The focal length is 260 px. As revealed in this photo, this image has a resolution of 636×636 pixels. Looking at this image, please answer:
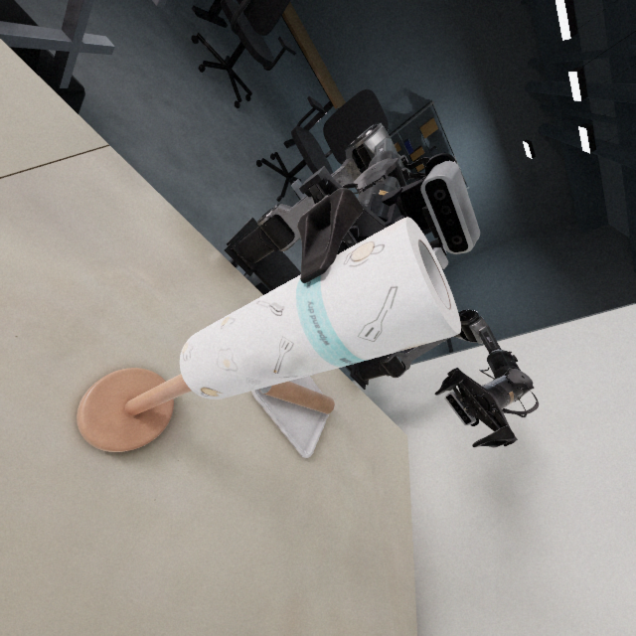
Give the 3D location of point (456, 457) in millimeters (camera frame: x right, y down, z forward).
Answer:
(543, 547, 1023)

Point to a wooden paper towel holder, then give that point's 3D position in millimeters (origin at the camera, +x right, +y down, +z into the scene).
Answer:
[124, 406], at (-305, 140, 412)

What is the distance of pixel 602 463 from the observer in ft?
2.536

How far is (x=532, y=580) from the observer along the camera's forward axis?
71.2 centimetres

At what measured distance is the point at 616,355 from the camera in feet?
3.025

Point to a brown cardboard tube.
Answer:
(321,400)

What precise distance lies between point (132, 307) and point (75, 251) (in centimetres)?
12.6

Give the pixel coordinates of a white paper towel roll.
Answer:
(357,307)

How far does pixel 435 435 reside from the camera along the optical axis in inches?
44.41

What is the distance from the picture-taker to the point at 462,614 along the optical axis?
0.749 meters

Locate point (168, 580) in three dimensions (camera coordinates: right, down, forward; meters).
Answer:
(-0.226, 0.398, 0.396)

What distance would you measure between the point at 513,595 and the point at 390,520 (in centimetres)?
34.4

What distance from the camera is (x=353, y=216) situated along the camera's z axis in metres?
0.192

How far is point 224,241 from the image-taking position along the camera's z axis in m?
1.796

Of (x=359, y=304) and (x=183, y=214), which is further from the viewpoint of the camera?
(x=183, y=214)

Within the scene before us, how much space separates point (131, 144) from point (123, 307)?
1.585 metres

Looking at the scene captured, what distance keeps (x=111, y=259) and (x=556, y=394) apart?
1401mm

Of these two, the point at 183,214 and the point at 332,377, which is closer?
the point at 332,377

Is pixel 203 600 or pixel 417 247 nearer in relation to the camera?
pixel 417 247

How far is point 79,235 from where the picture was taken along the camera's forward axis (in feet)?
1.540
